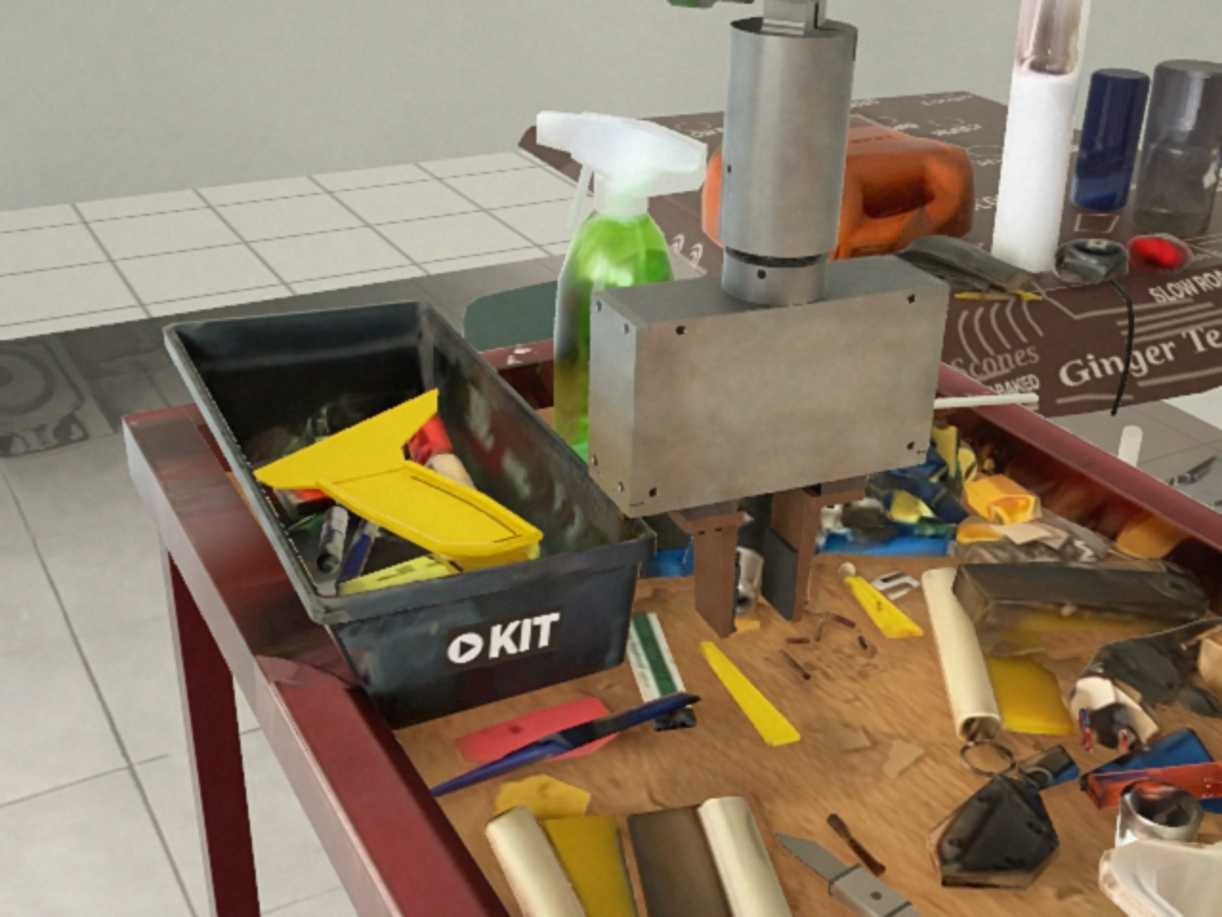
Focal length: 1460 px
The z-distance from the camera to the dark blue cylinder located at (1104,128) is 5.5 feet.
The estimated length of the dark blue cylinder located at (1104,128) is 0.5 feet.
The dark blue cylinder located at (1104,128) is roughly 0.2 feet across.
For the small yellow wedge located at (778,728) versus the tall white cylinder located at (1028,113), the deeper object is the tall white cylinder.
